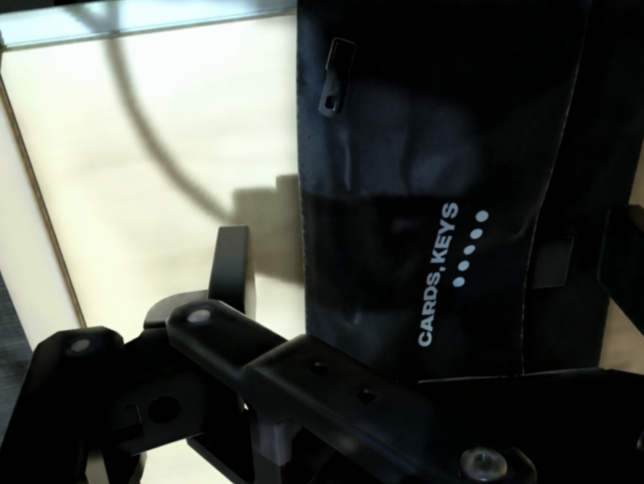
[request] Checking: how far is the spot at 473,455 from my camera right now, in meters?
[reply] 0.074 m.
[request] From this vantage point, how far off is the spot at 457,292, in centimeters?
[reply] 20.7 cm.
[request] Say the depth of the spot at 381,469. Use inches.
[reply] 3.1 in.
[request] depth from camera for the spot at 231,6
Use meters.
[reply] 0.183 m.
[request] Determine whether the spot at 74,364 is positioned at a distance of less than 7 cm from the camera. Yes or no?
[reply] No.
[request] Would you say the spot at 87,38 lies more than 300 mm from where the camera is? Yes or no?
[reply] No.
